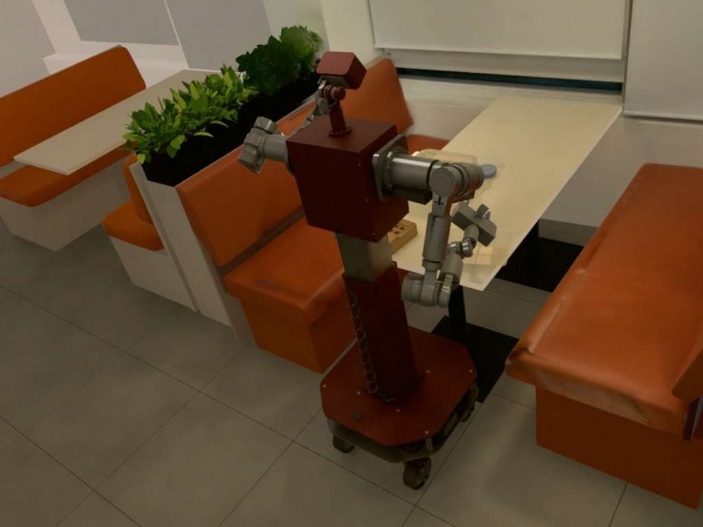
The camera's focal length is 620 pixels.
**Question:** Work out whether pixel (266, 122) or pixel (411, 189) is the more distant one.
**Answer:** pixel (266, 122)

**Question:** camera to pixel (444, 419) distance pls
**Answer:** about 212 centimeters

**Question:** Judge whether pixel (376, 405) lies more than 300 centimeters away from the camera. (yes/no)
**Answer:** no

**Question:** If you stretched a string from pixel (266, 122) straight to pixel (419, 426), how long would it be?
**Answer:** about 113 centimeters

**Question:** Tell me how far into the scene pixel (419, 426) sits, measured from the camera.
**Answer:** about 212 centimeters

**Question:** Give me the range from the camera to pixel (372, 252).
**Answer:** about 187 centimeters

